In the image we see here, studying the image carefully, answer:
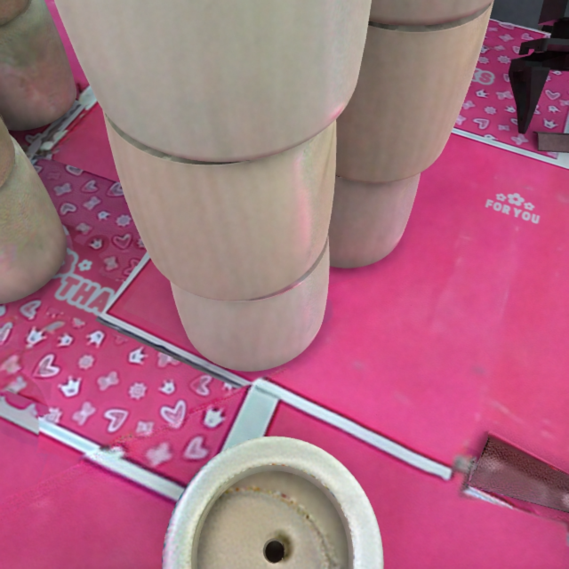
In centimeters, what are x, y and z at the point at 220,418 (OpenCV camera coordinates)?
(-5.7, 12.0, 42.2)

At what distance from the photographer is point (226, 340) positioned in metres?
0.380

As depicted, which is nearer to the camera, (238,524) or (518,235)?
(238,524)

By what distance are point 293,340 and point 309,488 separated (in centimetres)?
13.9

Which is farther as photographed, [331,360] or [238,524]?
[331,360]

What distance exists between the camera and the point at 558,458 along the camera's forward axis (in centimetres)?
40.6

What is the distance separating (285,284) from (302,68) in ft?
0.541

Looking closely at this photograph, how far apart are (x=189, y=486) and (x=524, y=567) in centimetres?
27.8

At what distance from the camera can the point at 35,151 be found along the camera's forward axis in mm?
591

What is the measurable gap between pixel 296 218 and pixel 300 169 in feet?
0.113

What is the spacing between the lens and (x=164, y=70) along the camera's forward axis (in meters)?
0.174

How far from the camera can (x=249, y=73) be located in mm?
175

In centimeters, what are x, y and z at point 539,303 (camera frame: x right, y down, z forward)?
(26.2, 2.0, 48.3)

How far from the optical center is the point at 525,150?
59.6 cm

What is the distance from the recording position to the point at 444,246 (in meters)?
0.519

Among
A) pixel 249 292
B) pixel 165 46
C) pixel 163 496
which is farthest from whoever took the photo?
pixel 163 496

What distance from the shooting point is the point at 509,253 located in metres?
0.515

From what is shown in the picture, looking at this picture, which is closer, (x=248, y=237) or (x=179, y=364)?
(x=248, y=237)

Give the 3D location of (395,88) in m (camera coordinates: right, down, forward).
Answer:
(0.072, -0.128, 0.308)

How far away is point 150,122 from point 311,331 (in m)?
0.261

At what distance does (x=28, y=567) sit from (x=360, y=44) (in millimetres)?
428

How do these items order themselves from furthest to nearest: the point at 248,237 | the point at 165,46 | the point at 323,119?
the point at 248,237, the point at 323,119, the point at 165,46

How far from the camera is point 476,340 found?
46.2 cm
